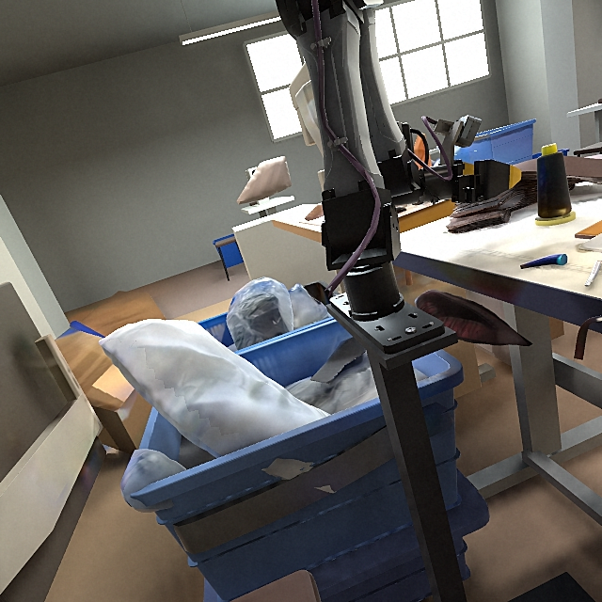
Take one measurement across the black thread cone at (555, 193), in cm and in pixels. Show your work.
Actual size ~ 13.0 cm
Endpoints: (555, 144), (555, 224)
Apparent size = 224 - 144 = 80 px
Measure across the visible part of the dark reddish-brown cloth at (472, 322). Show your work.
Actual size ~ 6.4 cm
Endpoints: (462, 340), (483, 306)
Apparent size = sqrt((483 - 462)**2 + (340 - 306)**2) = 40 px
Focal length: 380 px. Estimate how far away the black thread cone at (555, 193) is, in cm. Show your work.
Depth = focal length * actual size / apparent size = 380 * 13.0 / 80 = 61.8 cm
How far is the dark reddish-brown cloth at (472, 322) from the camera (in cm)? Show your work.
Depth = focal length * actual size / apparent size = 380 * 6.4 / 40 = 60.8 cm
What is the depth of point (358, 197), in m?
0.42
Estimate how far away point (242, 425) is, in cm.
62.8
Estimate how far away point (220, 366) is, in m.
0.69
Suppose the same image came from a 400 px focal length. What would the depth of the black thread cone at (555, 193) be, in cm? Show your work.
Depth = focal length * actual size / apparent size = 400 * 13.0 / 80 = 65.0 cm
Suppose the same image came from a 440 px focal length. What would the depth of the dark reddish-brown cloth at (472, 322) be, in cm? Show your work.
Depth = focal length * actual size / apparent size = 440 * 6.4 / 40 = 70.4 cm
